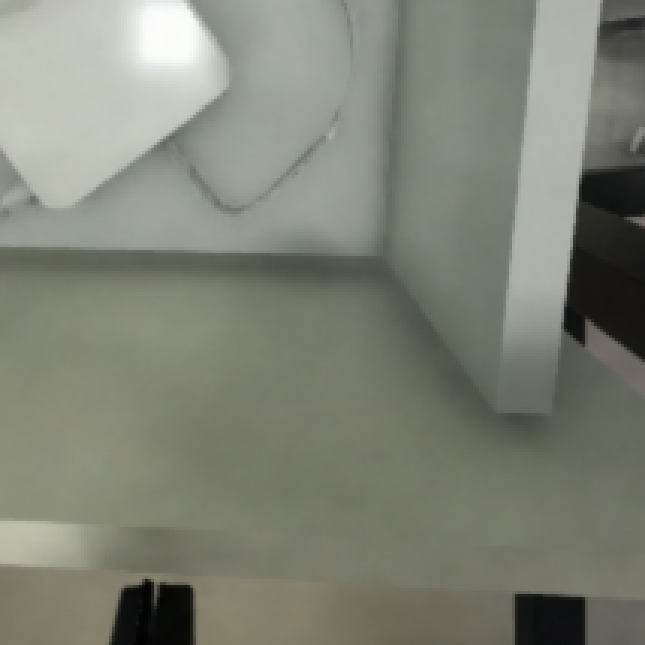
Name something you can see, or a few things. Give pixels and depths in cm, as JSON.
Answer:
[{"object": "white power adapter", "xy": [70, 91], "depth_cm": 15.8}]

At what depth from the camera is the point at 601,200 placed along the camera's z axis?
0.900m

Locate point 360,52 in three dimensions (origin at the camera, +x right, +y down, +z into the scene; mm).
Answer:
(14, -100, 196)

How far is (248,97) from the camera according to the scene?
19.7 centimetres

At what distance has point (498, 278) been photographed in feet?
0.457

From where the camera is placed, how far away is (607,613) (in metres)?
1.430

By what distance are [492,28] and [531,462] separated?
0.095 m

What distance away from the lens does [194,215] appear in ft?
0.705

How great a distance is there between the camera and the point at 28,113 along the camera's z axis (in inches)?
6.21

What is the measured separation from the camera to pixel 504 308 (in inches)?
5.45

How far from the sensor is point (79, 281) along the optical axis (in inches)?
8.10

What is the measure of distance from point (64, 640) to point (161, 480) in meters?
1.422

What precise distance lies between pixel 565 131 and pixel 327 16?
10.6 cm

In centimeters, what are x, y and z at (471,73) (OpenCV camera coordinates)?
(3.7, -6.4, 14.0)
